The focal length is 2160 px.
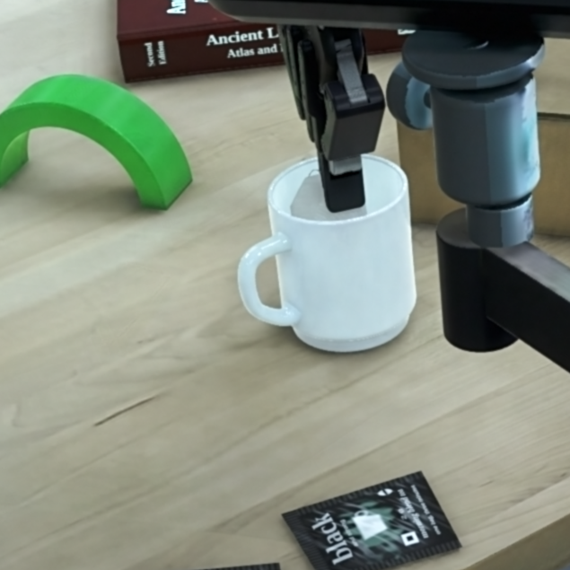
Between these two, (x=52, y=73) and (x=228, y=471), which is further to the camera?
(x=52, y=73)

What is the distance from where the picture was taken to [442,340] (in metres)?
1.23

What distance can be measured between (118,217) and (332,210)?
23.0cm

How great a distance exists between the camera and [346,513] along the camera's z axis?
3.596ft

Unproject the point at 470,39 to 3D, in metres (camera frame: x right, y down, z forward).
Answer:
(0.061, -0.080, 0.702)

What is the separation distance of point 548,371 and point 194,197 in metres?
0.31

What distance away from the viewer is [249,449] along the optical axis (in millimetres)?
1158

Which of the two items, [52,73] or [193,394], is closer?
[193,394]

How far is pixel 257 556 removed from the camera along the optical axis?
1.08 meters

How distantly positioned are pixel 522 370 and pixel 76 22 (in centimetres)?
59.1

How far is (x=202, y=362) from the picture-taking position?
4.047 ft

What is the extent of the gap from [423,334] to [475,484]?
0.470ft

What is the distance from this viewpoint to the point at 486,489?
1.11 meters

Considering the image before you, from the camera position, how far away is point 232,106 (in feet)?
4.92

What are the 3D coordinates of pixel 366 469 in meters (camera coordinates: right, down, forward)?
(0.043, 0.097, 1.133)

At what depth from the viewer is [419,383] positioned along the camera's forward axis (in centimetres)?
119.4

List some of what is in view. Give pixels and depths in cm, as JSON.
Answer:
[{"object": "green arch block", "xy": [154, 183], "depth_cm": 137.6}, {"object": "white mug", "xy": [337, 311], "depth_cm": 120.4}]

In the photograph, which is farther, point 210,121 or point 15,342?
point 210,121
